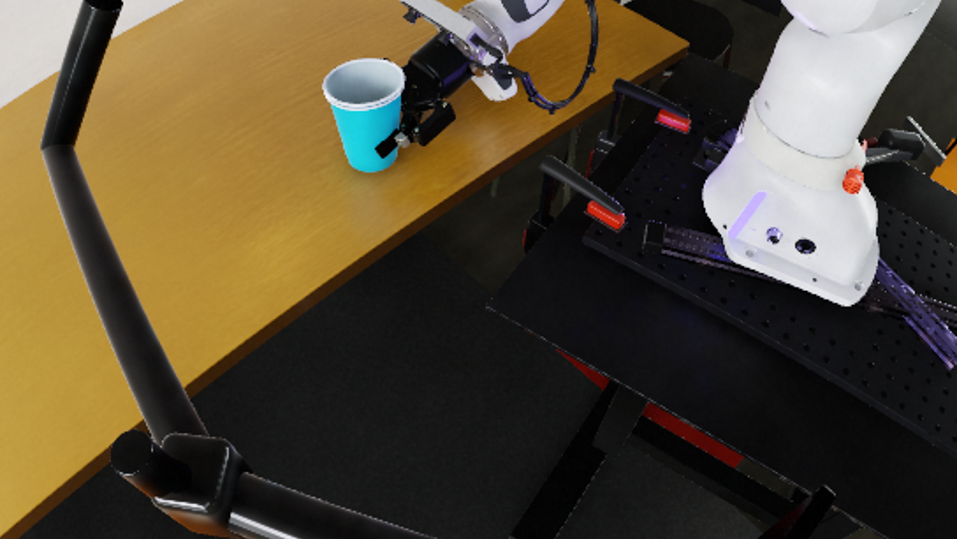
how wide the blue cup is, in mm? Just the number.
77

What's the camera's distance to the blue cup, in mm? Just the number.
799

